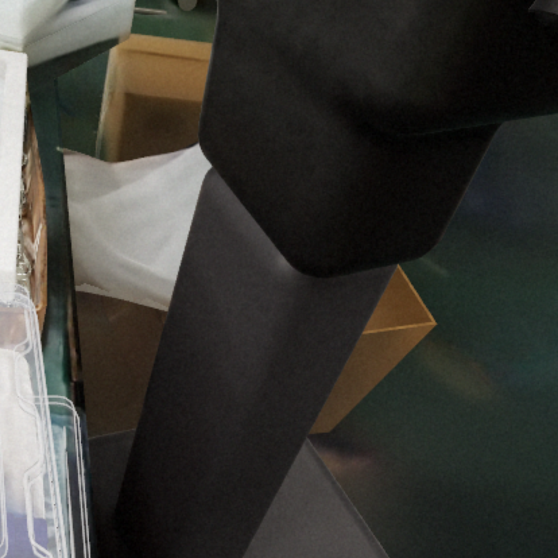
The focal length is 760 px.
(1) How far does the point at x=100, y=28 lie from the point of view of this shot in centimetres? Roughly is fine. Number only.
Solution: 98
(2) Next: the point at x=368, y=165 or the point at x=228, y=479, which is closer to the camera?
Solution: point at x=368, y=165
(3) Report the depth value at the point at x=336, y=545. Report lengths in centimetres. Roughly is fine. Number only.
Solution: 115
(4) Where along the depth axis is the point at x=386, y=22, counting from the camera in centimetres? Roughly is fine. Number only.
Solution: 49
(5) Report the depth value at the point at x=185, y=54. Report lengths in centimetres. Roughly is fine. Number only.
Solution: 221
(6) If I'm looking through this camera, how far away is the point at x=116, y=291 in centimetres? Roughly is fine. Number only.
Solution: 129
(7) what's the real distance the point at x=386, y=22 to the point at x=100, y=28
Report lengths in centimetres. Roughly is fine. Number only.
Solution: 59
